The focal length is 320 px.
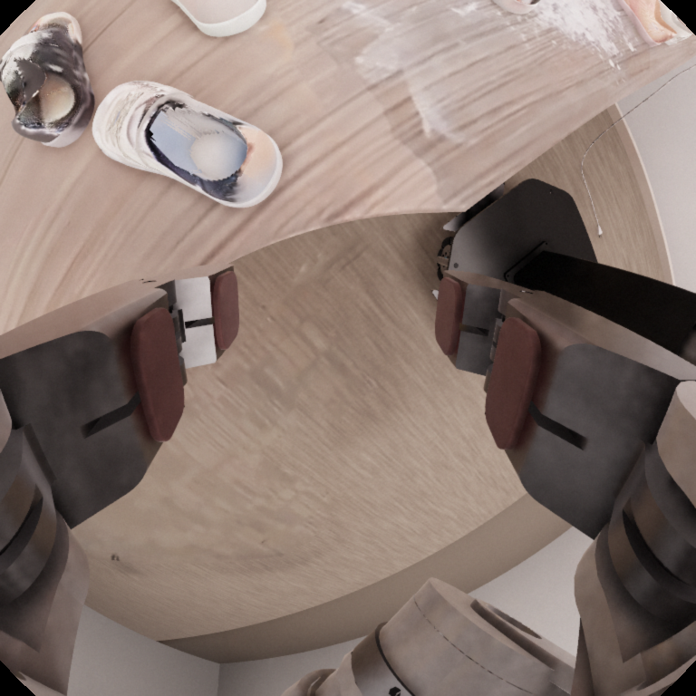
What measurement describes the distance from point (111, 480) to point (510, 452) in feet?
0.29

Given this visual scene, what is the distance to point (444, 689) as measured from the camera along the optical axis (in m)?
0.05

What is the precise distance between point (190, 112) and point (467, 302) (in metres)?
0.20

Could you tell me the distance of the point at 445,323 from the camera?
0.419ft

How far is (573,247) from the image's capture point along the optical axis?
765 millimetres

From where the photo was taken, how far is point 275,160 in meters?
0.20

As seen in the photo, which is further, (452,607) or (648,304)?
(648,304)

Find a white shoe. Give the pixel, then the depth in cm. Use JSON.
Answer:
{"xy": [239, 158], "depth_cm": 19.7}

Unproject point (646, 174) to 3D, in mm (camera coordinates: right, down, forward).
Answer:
(1354, -787, 853)

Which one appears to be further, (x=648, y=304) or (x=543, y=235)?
(x=543, y=235)

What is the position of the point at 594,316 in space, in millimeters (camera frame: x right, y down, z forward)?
(63, -8, 66)

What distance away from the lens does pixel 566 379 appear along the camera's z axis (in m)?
0.05

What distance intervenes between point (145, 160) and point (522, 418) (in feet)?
0.82

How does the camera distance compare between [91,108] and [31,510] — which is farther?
[91,108]

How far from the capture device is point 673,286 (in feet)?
1.17

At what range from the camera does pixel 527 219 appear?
2.383 feet

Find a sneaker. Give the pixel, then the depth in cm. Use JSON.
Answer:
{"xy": [75, 118], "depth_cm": 15.6}

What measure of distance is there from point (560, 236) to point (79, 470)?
1.03m

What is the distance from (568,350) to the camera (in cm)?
4.8
